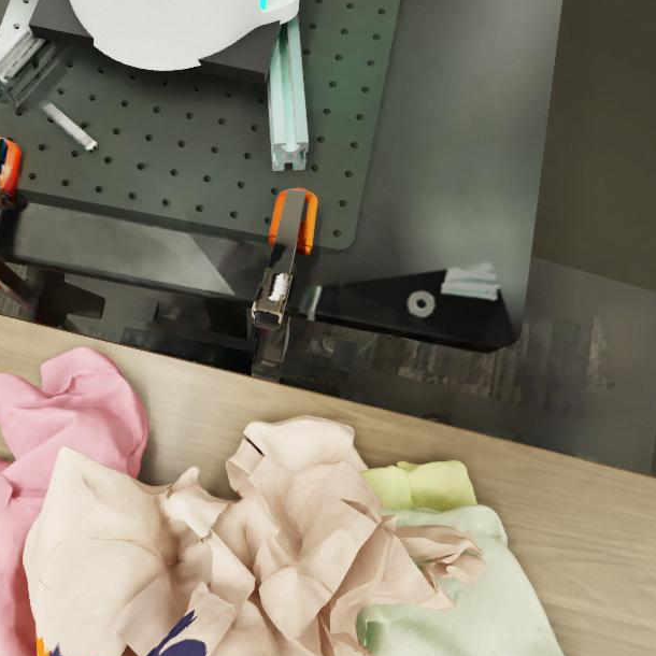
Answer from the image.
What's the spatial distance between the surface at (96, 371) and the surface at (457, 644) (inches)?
~12.3 inches.
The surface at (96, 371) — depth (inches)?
~10.1 inches.
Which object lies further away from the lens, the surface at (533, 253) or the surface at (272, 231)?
The surface at (533, 253).
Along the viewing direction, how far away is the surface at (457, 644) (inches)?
~8.9 inches.
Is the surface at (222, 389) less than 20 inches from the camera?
Yes.
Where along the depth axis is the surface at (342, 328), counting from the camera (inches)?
~43.1 inches.
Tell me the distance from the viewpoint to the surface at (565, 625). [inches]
~11.2 inches.
